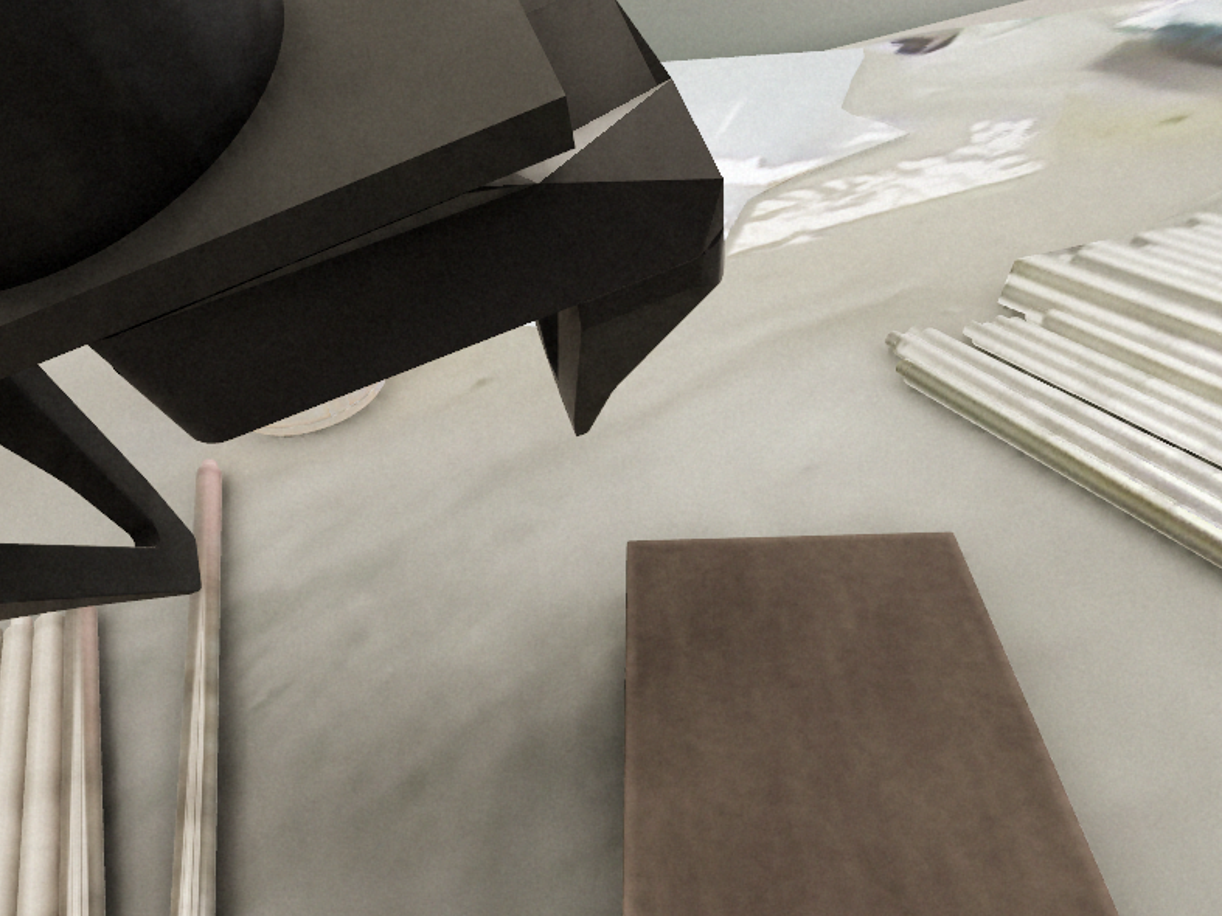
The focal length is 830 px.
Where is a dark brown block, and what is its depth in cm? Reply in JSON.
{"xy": [850, 722], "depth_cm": 14.4}
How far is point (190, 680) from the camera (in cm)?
19.7
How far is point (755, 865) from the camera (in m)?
0.13
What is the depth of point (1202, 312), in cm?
24.2
